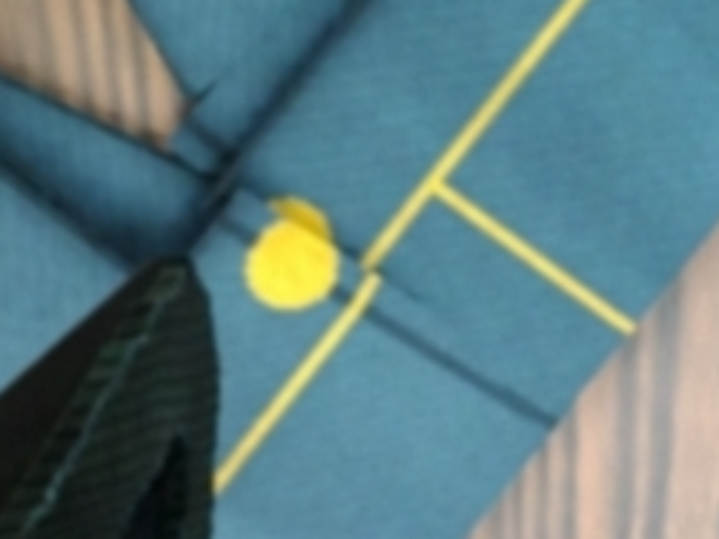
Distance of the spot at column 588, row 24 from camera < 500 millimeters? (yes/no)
yes

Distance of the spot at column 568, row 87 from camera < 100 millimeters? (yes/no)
no

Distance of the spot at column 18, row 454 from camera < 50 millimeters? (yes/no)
no

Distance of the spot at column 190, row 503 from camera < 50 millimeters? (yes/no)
no

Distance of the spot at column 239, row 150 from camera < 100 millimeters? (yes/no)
no

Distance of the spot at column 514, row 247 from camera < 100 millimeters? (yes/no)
no

